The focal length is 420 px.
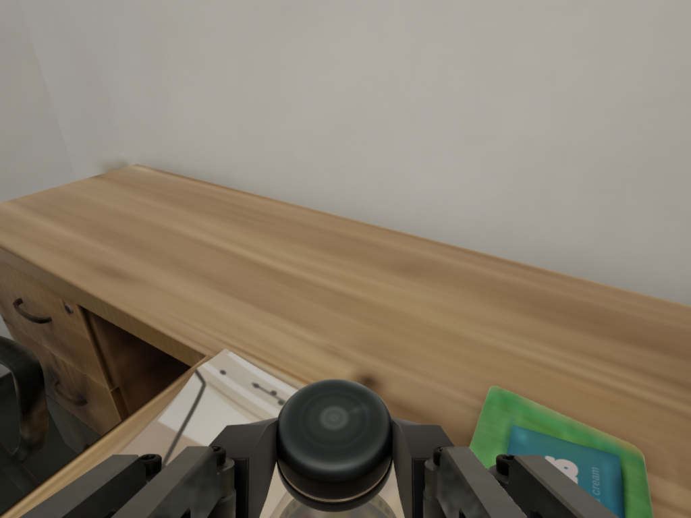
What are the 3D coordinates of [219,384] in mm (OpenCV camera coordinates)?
(-144, 144, 480)

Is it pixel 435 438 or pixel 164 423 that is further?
pixel 164 423

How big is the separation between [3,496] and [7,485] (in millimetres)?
20

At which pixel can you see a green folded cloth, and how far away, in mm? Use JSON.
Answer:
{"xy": [637, 492], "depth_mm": 353}

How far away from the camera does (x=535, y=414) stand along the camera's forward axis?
0.420 metres

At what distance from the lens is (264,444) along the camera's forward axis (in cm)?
11.8

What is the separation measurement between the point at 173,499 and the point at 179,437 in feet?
1.359

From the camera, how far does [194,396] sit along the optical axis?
18.41 inches

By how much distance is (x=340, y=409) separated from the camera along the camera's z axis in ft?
0.476

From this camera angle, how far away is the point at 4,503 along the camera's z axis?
0.703 m

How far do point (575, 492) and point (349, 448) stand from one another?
7.9cm

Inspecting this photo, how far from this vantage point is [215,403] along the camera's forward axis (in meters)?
0.460

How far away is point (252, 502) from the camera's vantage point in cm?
10.3

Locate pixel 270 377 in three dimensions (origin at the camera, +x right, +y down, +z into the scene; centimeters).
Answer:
(-8.9, 14.1, 49.8)

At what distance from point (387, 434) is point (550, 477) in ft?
0.243

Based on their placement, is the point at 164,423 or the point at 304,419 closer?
the point at 304,419

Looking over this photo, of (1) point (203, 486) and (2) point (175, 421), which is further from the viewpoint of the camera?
(2) point (175, 421)

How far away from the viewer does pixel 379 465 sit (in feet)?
0.435
